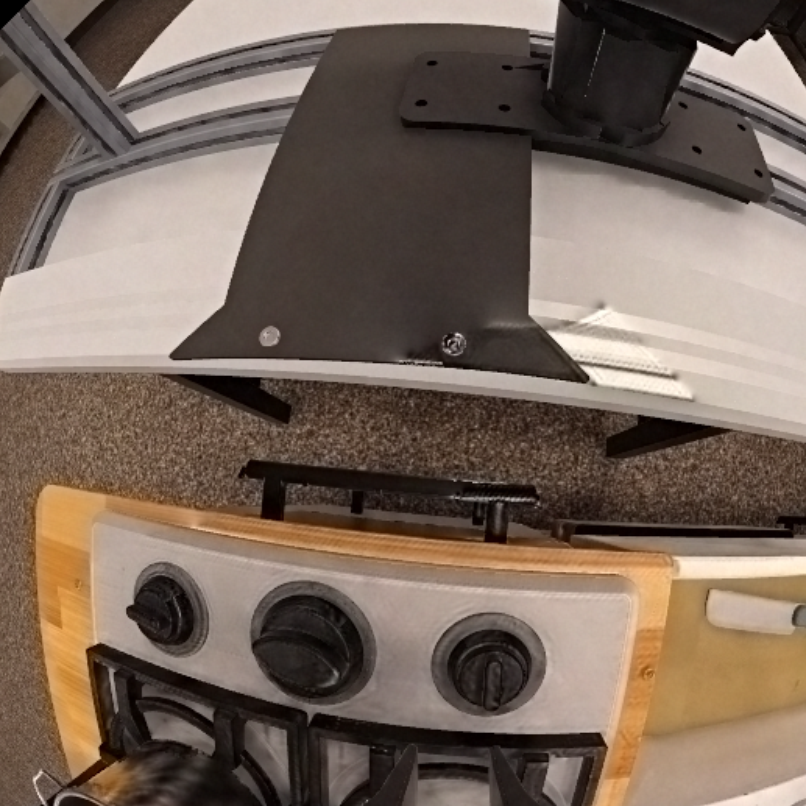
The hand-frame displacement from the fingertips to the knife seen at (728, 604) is 211 millimeters right, 5 millimeters up and 162 millimeters forward.
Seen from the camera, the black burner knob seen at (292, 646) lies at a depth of 149 millimeters.
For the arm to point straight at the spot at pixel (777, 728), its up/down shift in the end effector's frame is 114 millimeters down.
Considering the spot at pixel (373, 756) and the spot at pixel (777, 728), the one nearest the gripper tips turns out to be the spot at pixel (373, 756).
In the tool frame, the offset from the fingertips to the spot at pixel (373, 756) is 33 millimeters left, 24 millimeters down and 38 millimeters forward.
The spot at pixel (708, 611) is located 252 millimeters from the end effector's fingertips.
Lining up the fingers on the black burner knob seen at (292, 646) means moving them 63 millimeters left and 26 millimeters up.
